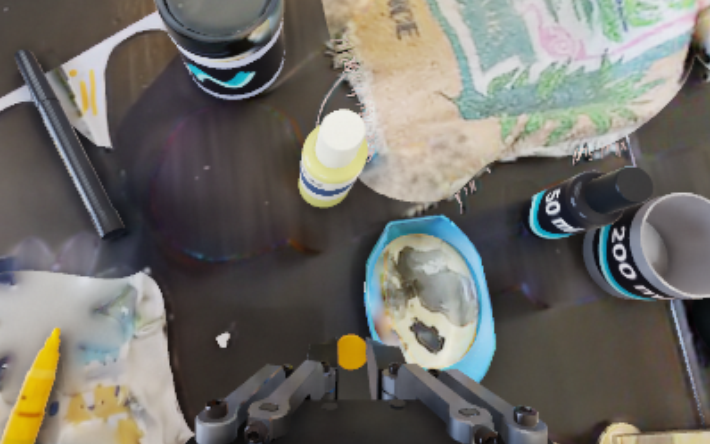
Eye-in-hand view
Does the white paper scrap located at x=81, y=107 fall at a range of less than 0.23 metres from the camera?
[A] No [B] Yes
A
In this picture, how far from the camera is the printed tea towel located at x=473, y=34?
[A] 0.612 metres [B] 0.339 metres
B
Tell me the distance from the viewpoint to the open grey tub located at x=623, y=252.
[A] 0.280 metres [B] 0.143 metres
A
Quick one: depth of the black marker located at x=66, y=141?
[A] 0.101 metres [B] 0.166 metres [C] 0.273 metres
C
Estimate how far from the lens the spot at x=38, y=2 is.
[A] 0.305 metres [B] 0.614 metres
A
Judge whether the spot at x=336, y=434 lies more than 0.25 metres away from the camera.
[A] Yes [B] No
B
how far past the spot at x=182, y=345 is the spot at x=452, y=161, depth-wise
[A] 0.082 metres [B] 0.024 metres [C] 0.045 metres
C
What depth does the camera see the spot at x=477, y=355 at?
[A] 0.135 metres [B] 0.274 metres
B
